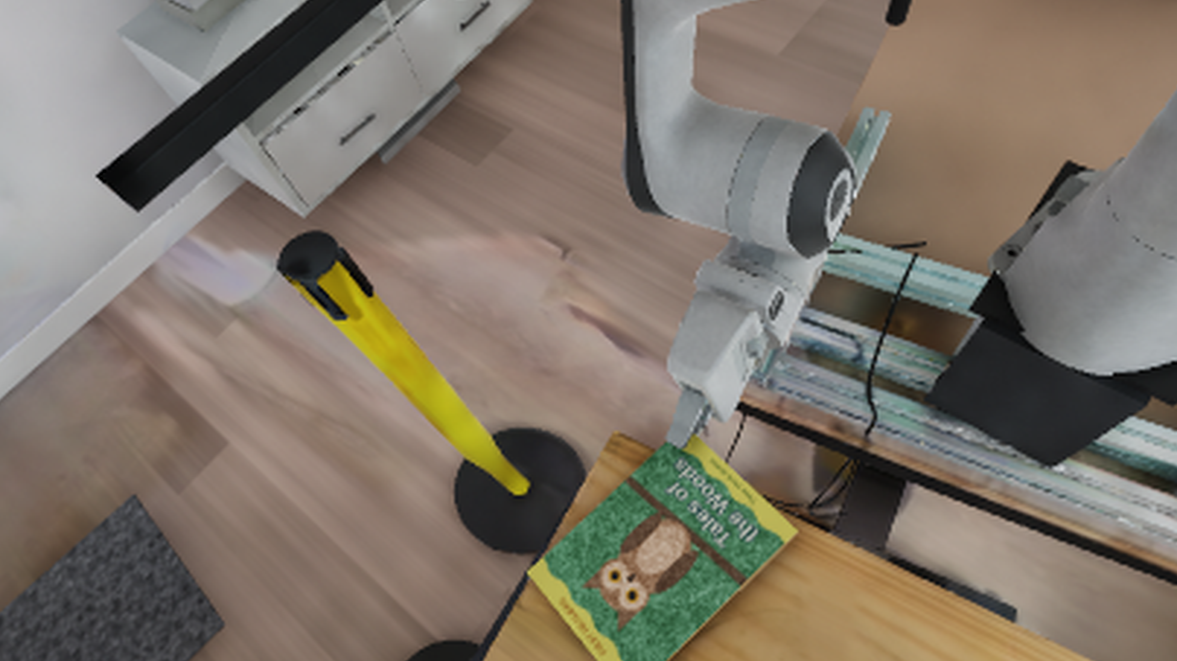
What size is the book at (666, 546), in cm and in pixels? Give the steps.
True span ~ 19.1 cm
Endpoints: (577, 637), (739, 474)
Apparent span = sqrt((739 - 577)**2 + (637 - 474)**2) = 230 px
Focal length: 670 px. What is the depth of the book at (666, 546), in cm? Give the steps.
Distance from the camera = focal length * true span / apparent span = 670 * 19.1 / 230 = 55.6 cm
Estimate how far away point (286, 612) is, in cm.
158.3
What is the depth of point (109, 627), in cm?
162.7
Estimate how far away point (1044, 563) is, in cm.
138.1
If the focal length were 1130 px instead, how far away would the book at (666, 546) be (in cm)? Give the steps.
Distance from the camera = focal length * true span / apparent span = 1130 * 19.1 / 230 = 93.8 cm
